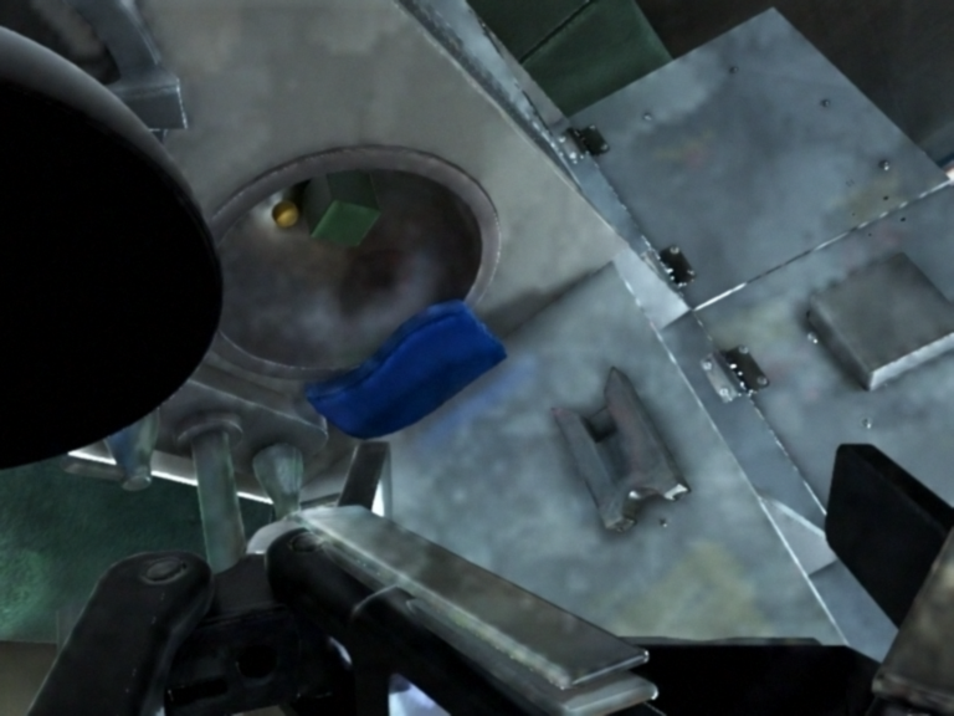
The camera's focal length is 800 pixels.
Projected onto the approach axis, the distance from the fingertips to the green cube @ 331,203 comes to 26cm.
The side offset from the fingertips to the green cube @ 331,203 works out to 10cm left.
Measured from the camera, the point at 667,480 is 39cm away.
In the camera picture, the jaws need to travel toward the green cube @ 331,203 by going up.
For the fingers to line up with the point at 667,480, the hand should shift 7cm right.
